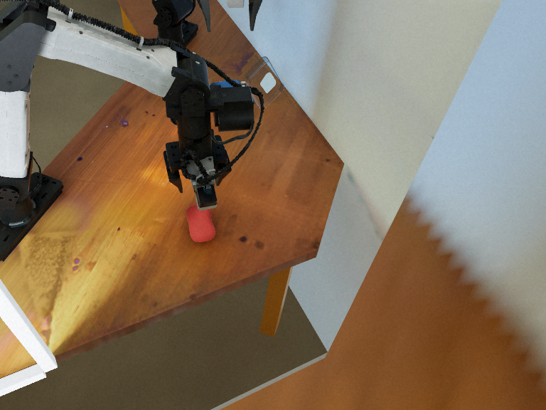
**Let me know the depth of pixel [66, 40]. Reply in plain English.**
Around 25.4 inches.

**Which of the two, pixel [9, 83] or the red soap bar at [203, 218], is further from the camera? Reply in plain English.**
The red soap bar at [203, 218] is deeper.

**Which is farther away in this picture, pixel [123, 73] or pixel [23, 235]? Reply in plain English.**
Pixel [23, 235] is further away.

**Could you check which is nearer to the camera, pixel [31, 60] or pixel [172, 180]? Reply in plain English.**
Pixel [31, 60] sits closer.

**What's the distance from my viewpoint to pixel [202, 237]? Reply in plain English.**
I'd say 37.7 inches.

**Distance, the red soap bar at [203, 218] to pixel [66, 40]? Reply in plain English.**
Best guess: 17.1 inches.

